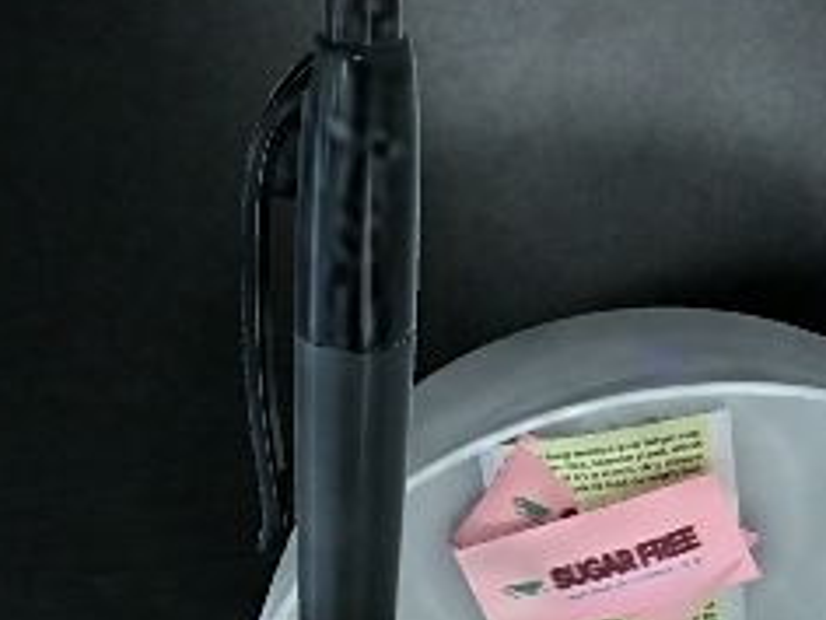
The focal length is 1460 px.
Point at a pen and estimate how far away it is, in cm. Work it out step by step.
Position in the image: (334, 110)
Edge pixels: (245, 378), (413, 378)
Span in the image = 413 - 245 = 168 px
Real span: about 1.4 cm
Distance = focal length * real span / span in the image = 1460 * 1.4 / 168 = 12.2 cm
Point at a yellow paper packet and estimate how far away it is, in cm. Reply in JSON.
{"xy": [621, 478], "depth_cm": 32.4}
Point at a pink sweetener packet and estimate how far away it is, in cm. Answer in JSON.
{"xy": [544, 499], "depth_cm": 32.6}
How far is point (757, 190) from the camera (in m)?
0.302
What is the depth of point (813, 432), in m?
0.317
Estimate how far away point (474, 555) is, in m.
0.330
